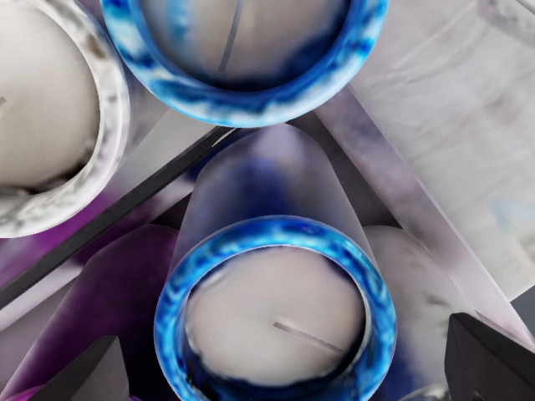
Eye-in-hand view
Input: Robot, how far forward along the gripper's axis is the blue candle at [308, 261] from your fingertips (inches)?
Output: 0.8 inches forward.
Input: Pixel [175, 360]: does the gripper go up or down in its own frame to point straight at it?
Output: You'd move down.
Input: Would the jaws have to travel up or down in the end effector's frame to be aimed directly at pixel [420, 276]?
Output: Shift down.
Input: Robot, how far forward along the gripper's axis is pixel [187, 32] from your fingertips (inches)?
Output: 1.2 inches forward.
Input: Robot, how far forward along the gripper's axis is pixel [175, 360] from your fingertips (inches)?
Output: 0.4 inches forward.
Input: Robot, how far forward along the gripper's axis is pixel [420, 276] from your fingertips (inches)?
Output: 2.6 inches forward.
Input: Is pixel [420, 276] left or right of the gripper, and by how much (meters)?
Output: 0.046 meters right, more or less.
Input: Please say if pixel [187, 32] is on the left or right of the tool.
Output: It's left for pixel [187, 32].
